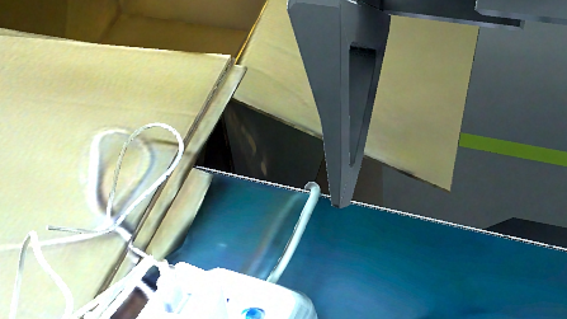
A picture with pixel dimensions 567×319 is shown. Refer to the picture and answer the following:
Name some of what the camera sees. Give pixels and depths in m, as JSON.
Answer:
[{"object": "power cord", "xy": [311, 206], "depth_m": 0.608}]

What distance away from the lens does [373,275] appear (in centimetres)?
57.7

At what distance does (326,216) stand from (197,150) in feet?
0.362

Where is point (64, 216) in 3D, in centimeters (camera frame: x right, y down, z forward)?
(-14.8, 3.9, 61.3)

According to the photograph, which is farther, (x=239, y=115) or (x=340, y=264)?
(x=239, y=115)

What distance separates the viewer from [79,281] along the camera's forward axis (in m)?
0.569

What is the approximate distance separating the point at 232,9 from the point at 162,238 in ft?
2.869

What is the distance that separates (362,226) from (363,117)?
0.897 feet

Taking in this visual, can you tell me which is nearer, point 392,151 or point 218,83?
point 218,83

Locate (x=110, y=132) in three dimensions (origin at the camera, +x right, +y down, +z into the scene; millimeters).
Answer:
(-128, -20, 673)

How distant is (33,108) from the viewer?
2.311ft

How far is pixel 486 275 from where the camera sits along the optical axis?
56.8cm

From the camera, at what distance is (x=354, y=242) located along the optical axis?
599mm

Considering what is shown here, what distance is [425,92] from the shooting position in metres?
0.872

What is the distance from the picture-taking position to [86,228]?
0.602 meters

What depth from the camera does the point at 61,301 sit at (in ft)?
1.834

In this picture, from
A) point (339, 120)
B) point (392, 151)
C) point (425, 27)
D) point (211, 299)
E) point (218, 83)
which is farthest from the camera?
point (425, 27)

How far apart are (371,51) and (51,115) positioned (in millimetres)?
406
